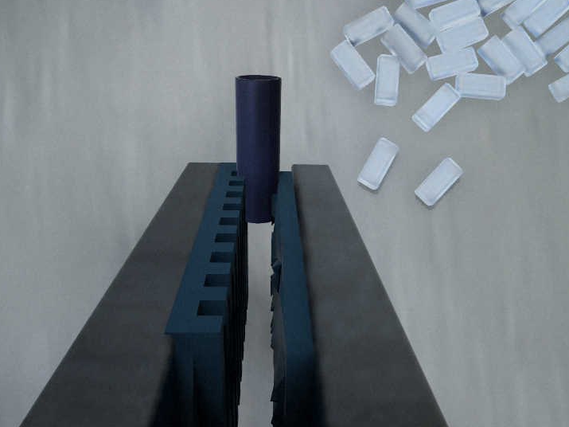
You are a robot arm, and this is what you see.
Estimate the camera's range to the dark navy sleeve located at [260, 95].
(A) 4.0 cm (B) 8.9 cm (C) 13.3 cm (D) 6.0 cm
D
What is the direct line distance between the dark navy sleeve located at [260, 95] and the pale blue rectangular block located at [376, 25]?
(A) 15.1 cm (B) 7.4 cm
B
Tell me the distance between point [273, 180] and point [495, 57].
(A) 8.8 cm (B) 15.2 cm
A
